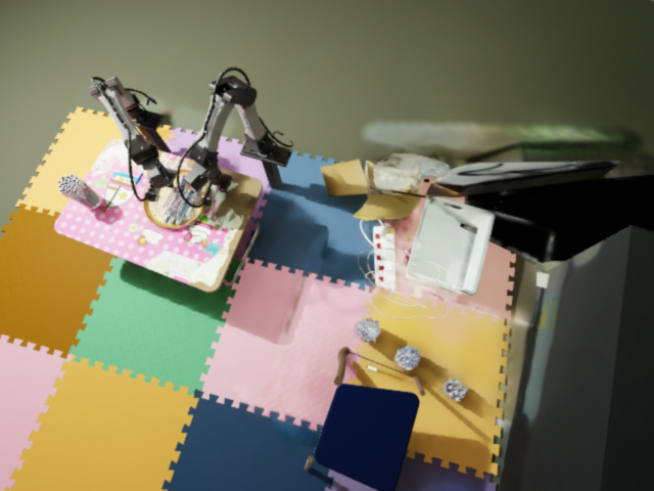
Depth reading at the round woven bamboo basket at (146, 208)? 152 centimetres
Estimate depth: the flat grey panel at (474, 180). 172 centimetres
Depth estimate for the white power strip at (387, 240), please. 172 centimetres
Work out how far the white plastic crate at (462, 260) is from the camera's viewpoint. 172 centimetres
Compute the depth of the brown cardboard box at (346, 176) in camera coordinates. 172 centimetres
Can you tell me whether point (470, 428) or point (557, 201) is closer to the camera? point (470, 428)
